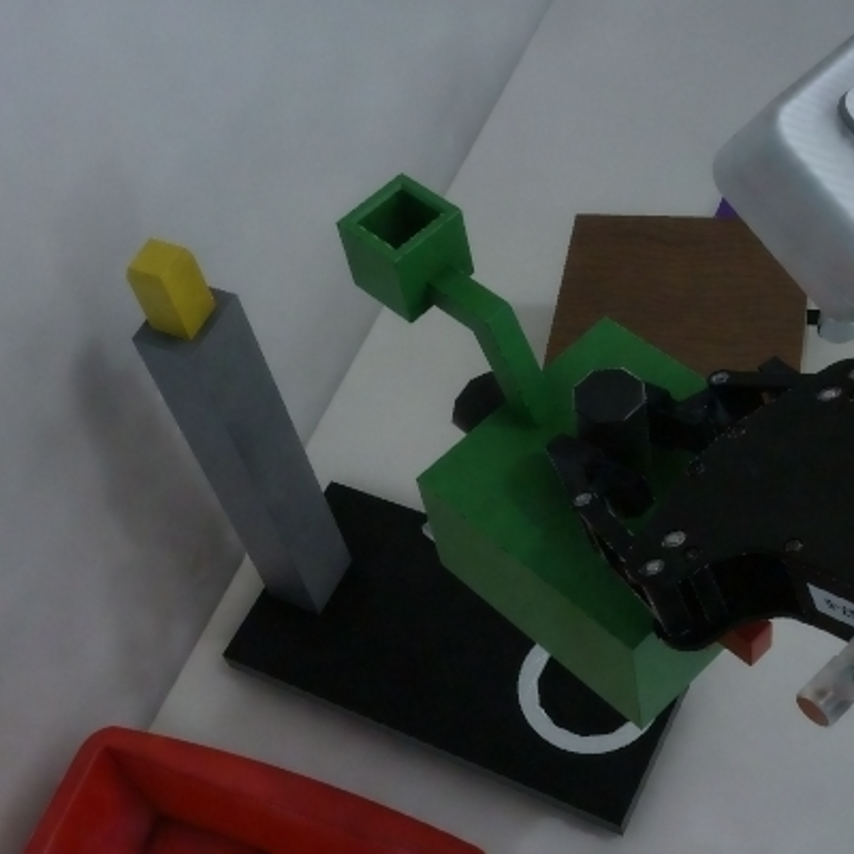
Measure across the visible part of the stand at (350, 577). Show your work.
Actual span: about 10.9 cm
Edges: (260, 680), (411, 508)
Span in the image = sqrt((411 - 260)^2 + (680 - 508)^2) = 229 px
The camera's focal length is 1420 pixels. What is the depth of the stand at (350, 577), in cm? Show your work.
Depth = focal length * actual span / span in the image = 1420 * 10.9 / 229 = 67.6 cm
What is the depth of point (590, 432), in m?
0.404
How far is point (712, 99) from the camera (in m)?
0.823
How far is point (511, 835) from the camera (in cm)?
59.1
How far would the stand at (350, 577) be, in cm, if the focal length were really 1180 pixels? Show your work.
Depth = focal length * actual span / span in the image = 1180 * 10.9 / 229 = 56.2 cm
